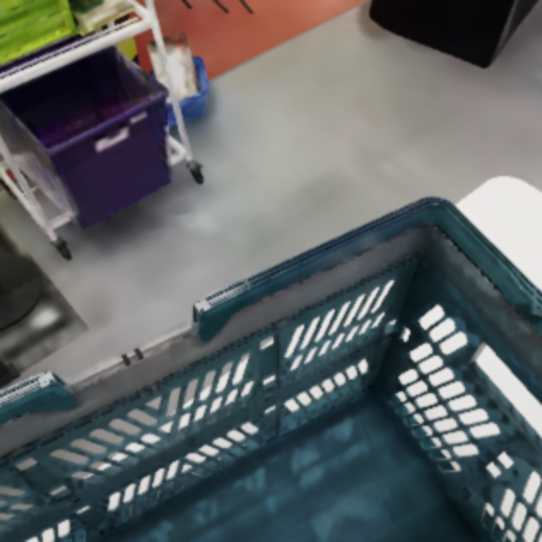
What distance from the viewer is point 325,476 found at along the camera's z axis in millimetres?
462

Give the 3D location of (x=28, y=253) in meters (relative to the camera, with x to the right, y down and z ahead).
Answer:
(-0.777, -0.020, 1.720)

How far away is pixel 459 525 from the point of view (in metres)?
0.430

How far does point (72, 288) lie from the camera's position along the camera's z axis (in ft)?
5.328

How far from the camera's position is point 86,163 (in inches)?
59.22

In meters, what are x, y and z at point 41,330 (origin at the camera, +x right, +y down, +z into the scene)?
(-0.676, 0.199, 1.521)

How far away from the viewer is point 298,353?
0.373 m

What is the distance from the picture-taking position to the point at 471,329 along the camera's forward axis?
1.124 feet

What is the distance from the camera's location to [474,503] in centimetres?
40.7

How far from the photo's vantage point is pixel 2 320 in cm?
151.0
